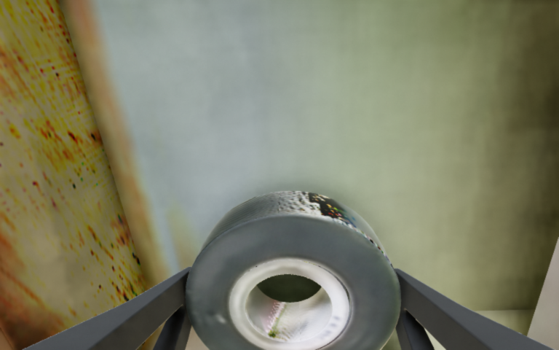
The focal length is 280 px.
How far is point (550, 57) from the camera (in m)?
0.10
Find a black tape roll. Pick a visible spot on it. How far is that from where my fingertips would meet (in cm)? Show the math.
Where the fingertips would meet: pixel (291, 280), depth ≈ 11.2 cm
Black tape roll: pixel (301, 223), depth ≈ 8.7 cm
Forward = object depth - fingertip depth = 8.7 - 11.2 = -2.5 cm
Right of the fingertips ≈ 0.2 cm
Down from the fingertips ≈ -2.7 cm
Distance = sqrt(forward^2 + right^2 + down^2) = sqrt((-2.5)^2 + 0.2^2 + (-2.7)^2) = 3.7 cm
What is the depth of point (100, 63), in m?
0.10
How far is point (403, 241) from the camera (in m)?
0.12
